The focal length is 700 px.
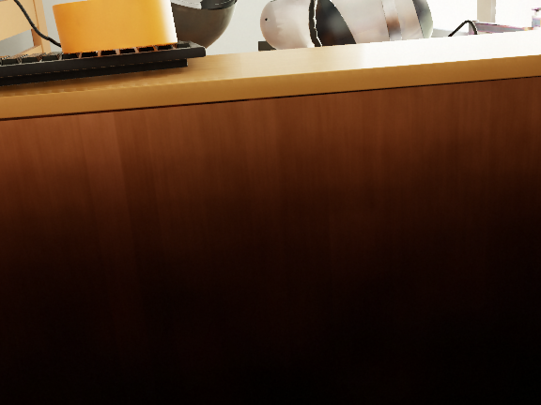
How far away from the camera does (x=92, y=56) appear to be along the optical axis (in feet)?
2.28

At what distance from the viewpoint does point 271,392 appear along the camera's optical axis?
30.13 inches

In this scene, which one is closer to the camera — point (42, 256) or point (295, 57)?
point (42, 256)

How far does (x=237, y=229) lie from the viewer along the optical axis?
0.70 metres

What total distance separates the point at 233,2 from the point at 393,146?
33.9 cm

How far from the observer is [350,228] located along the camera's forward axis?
27.72 inches

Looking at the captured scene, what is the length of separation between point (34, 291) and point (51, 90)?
0.679 feet

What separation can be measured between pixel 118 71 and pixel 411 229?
1.102 ft

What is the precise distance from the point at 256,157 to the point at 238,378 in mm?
250

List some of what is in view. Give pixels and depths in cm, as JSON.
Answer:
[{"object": "black keyboard", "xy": [132, 56], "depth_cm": 69.4}]

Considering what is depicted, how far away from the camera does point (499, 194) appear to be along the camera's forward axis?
0.70 meters

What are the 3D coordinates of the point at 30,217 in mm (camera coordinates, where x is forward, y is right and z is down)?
(682, -235, 14)

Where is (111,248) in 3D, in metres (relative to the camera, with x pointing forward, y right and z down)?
(0.698, -0.160, 0.047)

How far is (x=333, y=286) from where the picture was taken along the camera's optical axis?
72.5 cm

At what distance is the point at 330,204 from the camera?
694 mm

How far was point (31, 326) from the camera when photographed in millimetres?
722

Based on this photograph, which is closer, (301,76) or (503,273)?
(301,76)

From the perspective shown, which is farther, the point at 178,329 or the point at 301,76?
the point at 178,329
